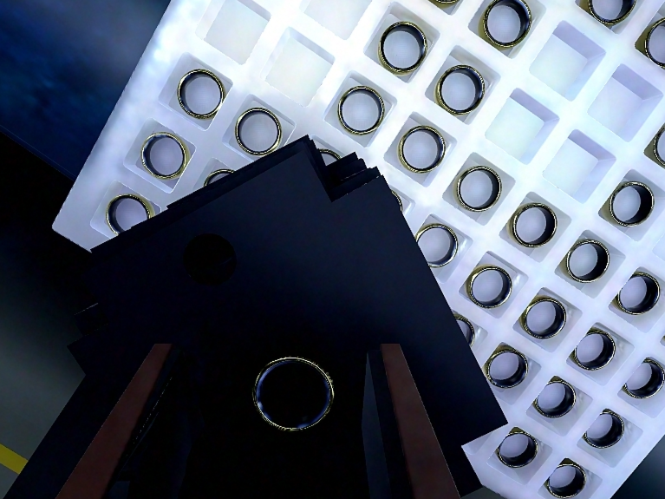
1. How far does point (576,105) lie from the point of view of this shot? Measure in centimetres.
It's 20.3 centimetres away.
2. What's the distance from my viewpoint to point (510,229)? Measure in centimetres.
Depth: 21.8 centimetres.
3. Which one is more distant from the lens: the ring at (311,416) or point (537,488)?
Point (537,488) is further.
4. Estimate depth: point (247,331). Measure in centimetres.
It's about 11.9 centimetres away.
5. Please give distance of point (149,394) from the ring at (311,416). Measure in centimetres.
Around 5.4 centimetres, point to point.
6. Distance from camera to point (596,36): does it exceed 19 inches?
no
